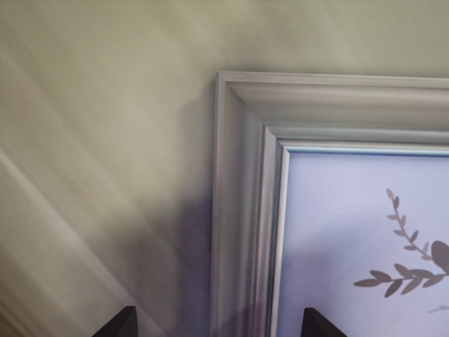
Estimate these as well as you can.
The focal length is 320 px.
Which vertical adjustment, up or down in the camera picture, aims the jaws straight at point [436, 158]?
Options: down | up
-> up
For the fingertips, which is closer: point [391, 10] or point [103, 268]?
Options: point [103, 268] | point [391, 10]
-> point [103, 268]
Point [436, 158] is on the left or the right of the end effector?
Options: right | left
-> right
